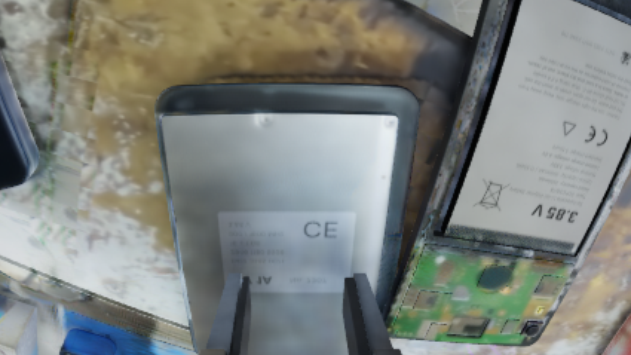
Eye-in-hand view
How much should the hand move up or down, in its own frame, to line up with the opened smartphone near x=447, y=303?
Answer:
down: 1.2 centimeters
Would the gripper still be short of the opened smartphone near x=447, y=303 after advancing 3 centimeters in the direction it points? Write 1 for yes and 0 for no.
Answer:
0
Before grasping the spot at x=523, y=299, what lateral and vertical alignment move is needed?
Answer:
right: 8.9 centimeters / down: 1.2 centimeters
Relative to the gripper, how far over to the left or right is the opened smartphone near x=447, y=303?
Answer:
right: 5.7 centimeters
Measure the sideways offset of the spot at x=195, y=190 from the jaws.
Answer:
left: 3.3 centimeters
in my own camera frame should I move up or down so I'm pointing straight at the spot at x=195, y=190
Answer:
up
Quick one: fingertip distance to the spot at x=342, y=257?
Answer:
approx. 2.2 centimeters
